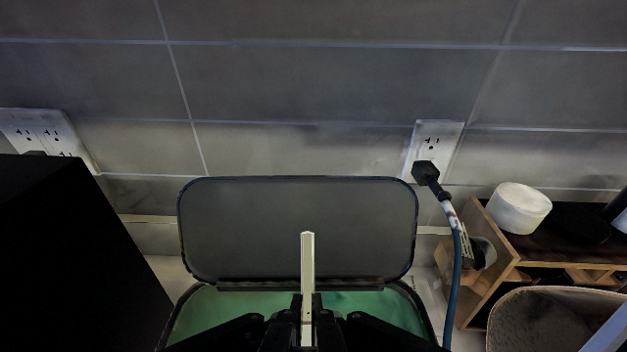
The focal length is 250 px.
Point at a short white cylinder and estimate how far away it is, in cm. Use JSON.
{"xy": [531, 207], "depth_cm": 32.2}
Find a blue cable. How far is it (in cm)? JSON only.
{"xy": [459, 250], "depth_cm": 27.8}
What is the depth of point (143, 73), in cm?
33.2
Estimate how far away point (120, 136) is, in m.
0.391
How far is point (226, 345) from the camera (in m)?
0.121
